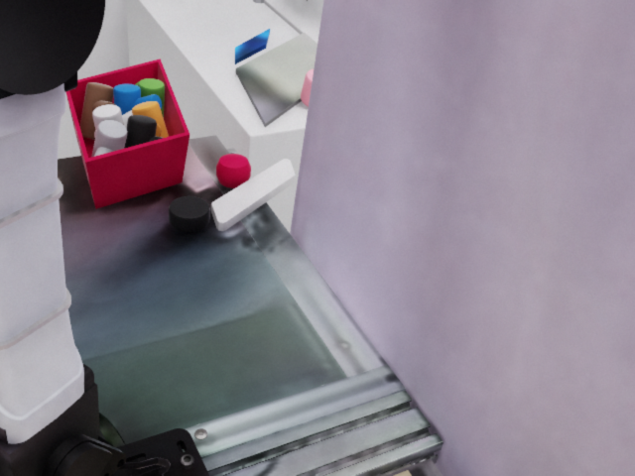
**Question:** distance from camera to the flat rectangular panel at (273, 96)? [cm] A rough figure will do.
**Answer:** 110

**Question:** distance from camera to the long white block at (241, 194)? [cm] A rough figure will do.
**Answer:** 84

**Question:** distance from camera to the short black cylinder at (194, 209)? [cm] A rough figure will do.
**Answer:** 79

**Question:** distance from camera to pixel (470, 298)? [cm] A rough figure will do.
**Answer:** 54

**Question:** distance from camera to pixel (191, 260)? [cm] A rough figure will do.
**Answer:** 75

